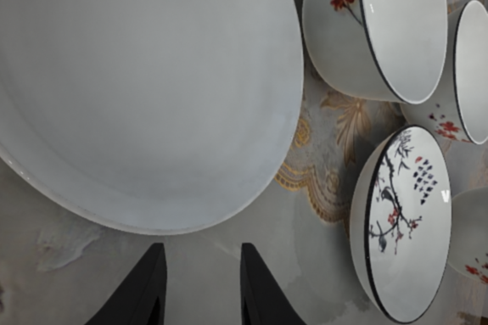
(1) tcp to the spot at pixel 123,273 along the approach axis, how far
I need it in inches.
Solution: I'd say 1.7 in.
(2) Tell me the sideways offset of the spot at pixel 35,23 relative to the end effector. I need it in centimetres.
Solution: Around 7.0 cm to the left.
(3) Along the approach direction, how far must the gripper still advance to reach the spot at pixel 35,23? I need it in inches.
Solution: Around 3.2 in forward.
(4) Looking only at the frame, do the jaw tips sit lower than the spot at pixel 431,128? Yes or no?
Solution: Yes.
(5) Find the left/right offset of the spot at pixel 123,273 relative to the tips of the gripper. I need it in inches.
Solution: From here, 1.7 in to the left.
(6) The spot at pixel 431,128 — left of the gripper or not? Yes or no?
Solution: no
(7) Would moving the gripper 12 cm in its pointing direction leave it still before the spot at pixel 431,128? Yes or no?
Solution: yes
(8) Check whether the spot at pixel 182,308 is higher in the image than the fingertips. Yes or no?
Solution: No.
